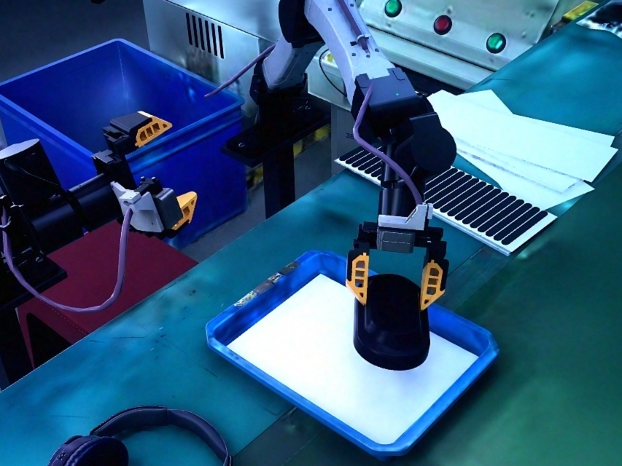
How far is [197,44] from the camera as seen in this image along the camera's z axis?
259.5 centimetres

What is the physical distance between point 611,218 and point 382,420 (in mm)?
565

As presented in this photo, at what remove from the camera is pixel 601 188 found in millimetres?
1455

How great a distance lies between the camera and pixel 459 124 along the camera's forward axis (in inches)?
63.49

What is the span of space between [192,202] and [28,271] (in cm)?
33.6

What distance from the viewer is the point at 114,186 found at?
101.0 cm

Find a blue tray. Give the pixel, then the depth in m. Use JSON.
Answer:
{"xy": [302, 271], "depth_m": 1.264}

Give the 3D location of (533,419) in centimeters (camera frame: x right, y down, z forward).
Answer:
(27.0, 22.7, 106.7)

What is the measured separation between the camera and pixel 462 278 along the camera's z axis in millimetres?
1278

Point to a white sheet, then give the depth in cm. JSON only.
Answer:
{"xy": [467, 128], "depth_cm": 160.0}

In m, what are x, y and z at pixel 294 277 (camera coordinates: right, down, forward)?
(-0.024, 0.063, 1.253)

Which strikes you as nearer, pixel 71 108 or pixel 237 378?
pixel 237 378

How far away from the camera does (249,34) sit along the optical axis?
2.413m

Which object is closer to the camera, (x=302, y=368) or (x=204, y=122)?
(x=302, y=368)

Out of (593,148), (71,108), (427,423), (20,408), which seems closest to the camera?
(427,423)

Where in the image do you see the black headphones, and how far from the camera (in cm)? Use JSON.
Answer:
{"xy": [77, 450], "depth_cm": 94.3}

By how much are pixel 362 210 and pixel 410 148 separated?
41.7 cm

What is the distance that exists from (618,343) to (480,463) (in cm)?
28.7

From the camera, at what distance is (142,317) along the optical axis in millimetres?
1225

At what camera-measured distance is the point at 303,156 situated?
294.9 centimetres
